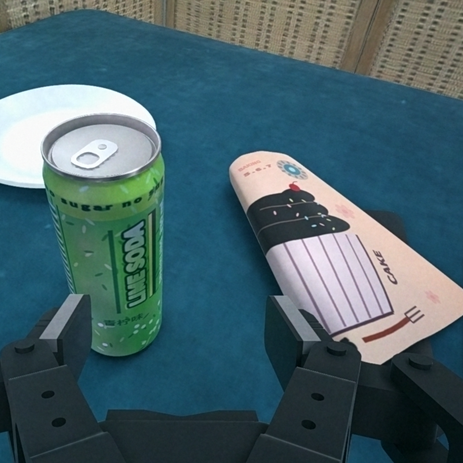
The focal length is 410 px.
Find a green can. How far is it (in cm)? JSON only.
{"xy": [125, 262], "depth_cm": 20.0}
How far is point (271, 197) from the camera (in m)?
0.33
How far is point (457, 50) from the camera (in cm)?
79.4
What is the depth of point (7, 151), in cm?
43.2
